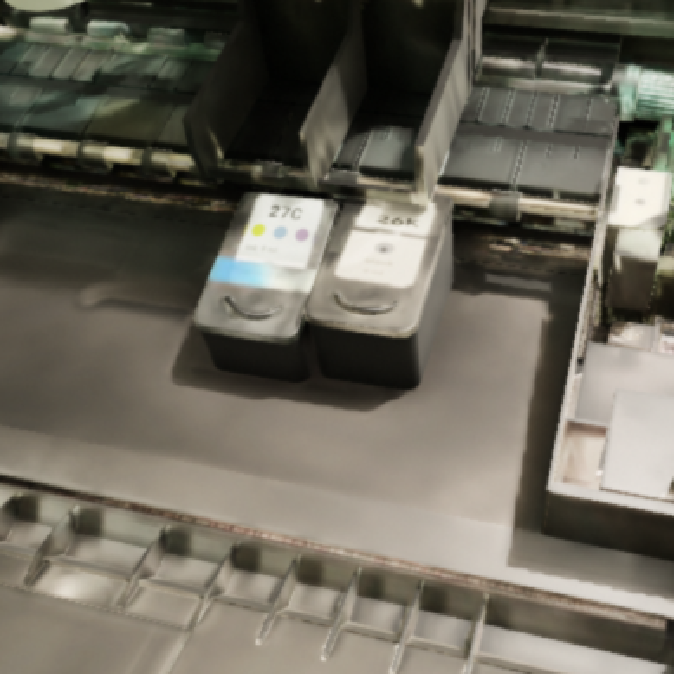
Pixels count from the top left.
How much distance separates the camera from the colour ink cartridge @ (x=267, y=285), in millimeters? 275
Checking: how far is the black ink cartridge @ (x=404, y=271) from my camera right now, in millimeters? 268
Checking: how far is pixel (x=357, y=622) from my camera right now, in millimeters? 241
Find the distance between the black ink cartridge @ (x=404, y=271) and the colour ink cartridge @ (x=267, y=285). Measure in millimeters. 41
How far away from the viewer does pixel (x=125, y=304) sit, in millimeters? 318
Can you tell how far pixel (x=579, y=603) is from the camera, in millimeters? 233
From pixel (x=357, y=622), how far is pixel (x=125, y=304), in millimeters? 140
